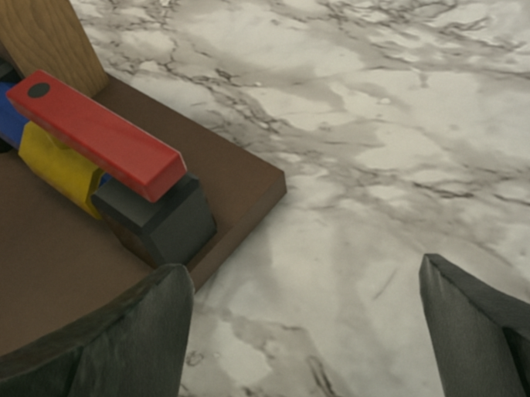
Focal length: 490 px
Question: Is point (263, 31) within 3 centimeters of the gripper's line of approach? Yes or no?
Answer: No

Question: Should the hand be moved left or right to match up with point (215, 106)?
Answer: Left

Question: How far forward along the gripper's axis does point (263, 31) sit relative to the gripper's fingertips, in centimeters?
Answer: 23 centimeters

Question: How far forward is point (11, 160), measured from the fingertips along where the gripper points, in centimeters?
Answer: 11 centimeters

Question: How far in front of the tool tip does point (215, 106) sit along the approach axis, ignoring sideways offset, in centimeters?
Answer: 16 centimeters

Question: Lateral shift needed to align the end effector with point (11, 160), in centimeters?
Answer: 15 centimeters left

